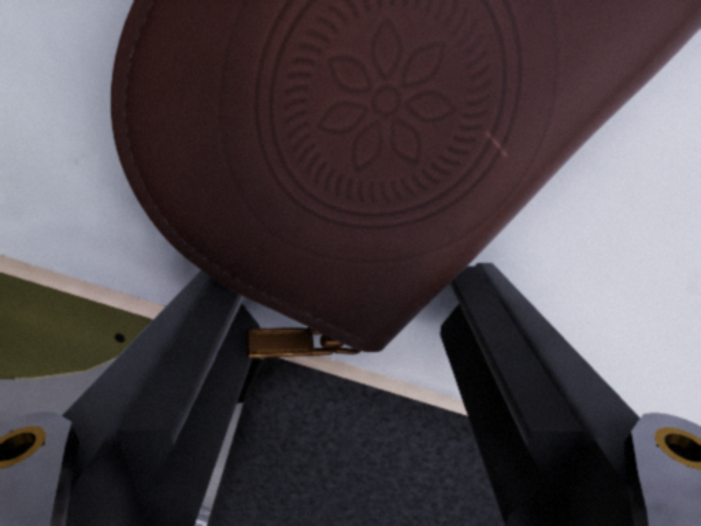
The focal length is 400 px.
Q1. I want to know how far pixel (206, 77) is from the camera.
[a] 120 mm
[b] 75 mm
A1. [b] 75 mm

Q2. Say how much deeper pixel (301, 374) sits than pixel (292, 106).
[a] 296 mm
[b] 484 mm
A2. [a] 296 mm

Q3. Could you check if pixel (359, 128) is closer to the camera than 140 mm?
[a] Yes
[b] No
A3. [a] Yes

